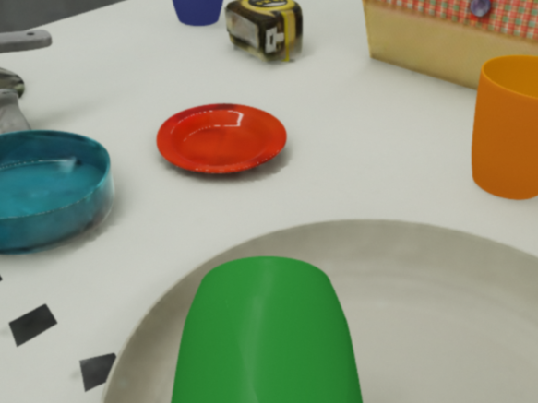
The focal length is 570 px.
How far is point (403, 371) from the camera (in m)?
0.273
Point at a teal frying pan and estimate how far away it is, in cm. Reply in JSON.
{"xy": [10, 207], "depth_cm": 37.0}
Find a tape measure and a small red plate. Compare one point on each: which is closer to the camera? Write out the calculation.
Tape measure: pixel (278, 36), depth ≈ 57.0 cm
Small red plate: pixel (192, 129), depth ≈ 45.5 cm
Compare the depths: 45.5 < 57.0
Answer: small red plate
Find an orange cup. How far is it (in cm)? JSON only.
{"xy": [512, 124], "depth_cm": 35.8}
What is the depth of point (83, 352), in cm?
28.0
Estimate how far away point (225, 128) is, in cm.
46.1
